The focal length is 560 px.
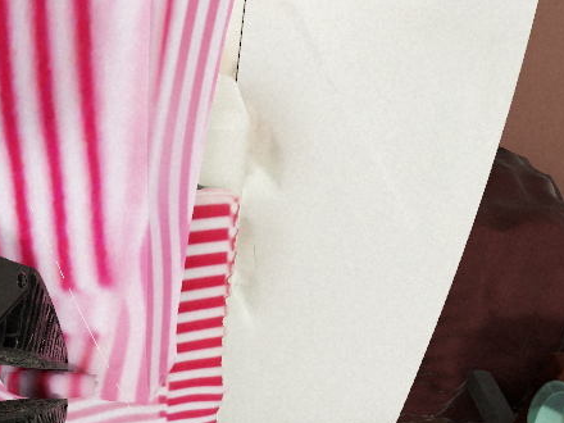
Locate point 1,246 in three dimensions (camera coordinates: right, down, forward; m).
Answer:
(-0.093, 0.009, 0.171)

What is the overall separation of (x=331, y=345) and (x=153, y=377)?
16.13 inches

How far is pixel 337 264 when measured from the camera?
53.9cm

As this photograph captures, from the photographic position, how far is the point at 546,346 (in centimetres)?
96.6

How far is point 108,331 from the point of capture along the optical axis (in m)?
0.187

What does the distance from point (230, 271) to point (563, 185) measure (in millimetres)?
1436

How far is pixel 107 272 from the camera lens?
0.596 ft

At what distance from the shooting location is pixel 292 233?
1.689 feet

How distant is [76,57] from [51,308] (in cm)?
7.8

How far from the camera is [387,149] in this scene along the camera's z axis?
489mm

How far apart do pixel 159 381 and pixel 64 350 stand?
0.143 ft

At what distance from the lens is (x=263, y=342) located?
0.572 metres

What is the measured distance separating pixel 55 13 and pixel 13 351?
0.322 feet

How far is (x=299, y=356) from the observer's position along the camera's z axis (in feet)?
1.932

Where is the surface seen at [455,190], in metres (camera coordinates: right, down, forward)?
(0.165, -0.024, 0.519)

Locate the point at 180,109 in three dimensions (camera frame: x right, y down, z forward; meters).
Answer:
(-0.034, -0.035, 0.187)

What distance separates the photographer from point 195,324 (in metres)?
0.265
